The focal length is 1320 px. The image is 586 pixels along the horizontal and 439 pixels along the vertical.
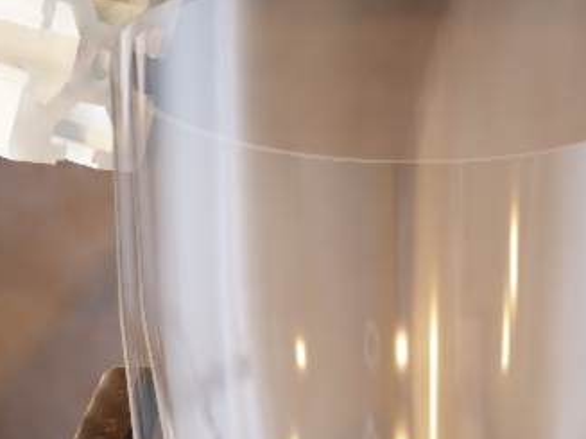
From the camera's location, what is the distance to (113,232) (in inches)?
11.28

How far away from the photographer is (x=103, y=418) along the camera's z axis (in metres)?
0.158

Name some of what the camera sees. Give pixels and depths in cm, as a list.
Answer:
- clear tumbler [325, 165]: 13.1 cm

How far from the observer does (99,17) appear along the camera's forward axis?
0.856ft

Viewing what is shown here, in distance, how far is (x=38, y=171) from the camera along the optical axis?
0.296 m
